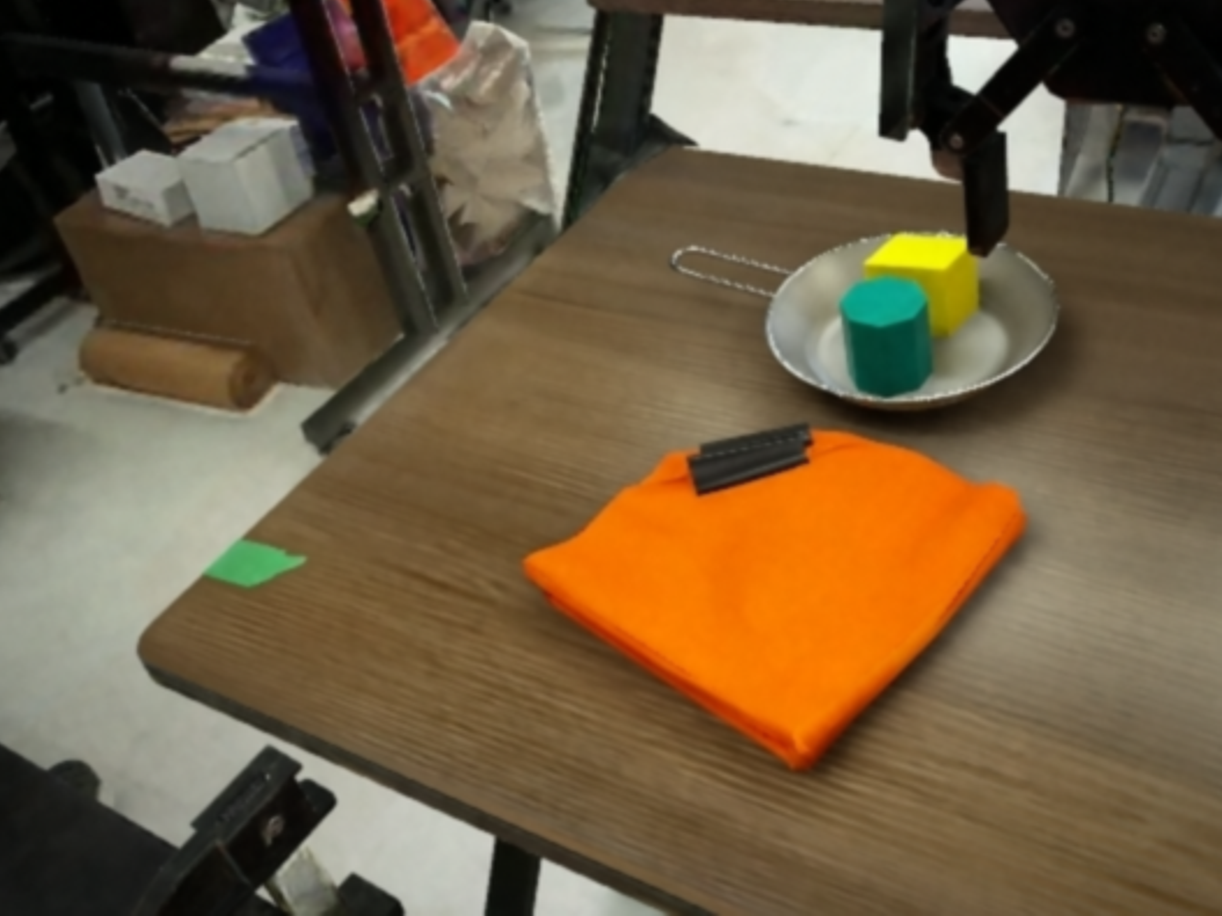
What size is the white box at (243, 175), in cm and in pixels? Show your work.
Actual size ≈ 16.0 cm
Edge pixels: (223, 125), (265, 229)
Apparent size = √((265 − 223)² + (229 − 125)²) = 112 px
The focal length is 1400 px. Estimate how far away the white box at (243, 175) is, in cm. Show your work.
Depth = focal length × actual size ÷ apparent size = 1400 × 16.0 ÷ 112 = 200.0 cm
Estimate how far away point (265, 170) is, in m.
1.858
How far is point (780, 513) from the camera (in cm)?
56.7
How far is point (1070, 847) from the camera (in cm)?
45.0
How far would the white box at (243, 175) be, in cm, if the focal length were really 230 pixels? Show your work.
Depth = focal length × actual size ÷ apparent size = 230 × 16.0 ÷ 112 = 32.9 cm
